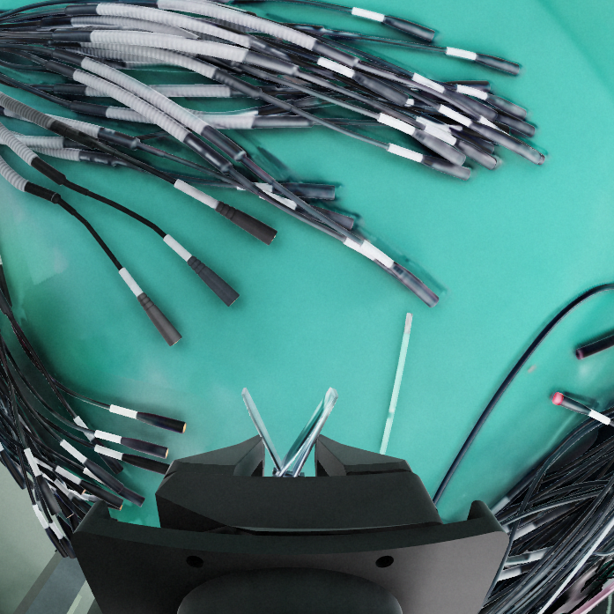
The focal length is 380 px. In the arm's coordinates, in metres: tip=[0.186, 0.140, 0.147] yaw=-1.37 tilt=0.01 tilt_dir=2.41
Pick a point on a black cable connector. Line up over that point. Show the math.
Black cable connector: at (168, 334)
Where the gripper would land: (290, 395)
Gap right in the picture ≈ -0.071 m
Gap up in the picture ≈ 0.041 m
Picture right, in the arm's axes = (cos(yaw), sin(yaw)) = (cos(-1.37), sin(-1.37)) = (0.199, -0.980)
Picture up, in the arm's axes = (-sin(yaw), cos(yaw)) = (0.980, 0.199)
Move = gap right × picture right + gap up × picture up = -0.071 × (0.199, -0.980) + 0.041 × (0.980, 0.199) = (0.026, 0.078) m
Target = tip + move = (0.186, 0.140) + (0.026, 0.078) = (0.212, 0.218) m
Distance to move = √(0.026² + 0.078²) = 0.082 m
Lined up before the move (within 0.02 m)? 0.082 ≥ 0.02, so no
